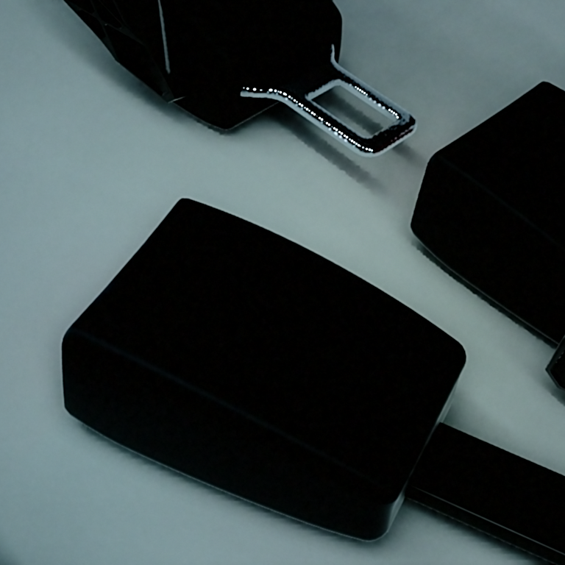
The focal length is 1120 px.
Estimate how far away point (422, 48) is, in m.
0.351
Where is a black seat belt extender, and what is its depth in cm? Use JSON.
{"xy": [297, 37], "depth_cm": 30.9}
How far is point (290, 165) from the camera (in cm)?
30.8
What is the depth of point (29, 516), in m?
0.228
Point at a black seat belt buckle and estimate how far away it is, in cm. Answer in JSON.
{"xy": [246, 342], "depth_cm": 22.3}
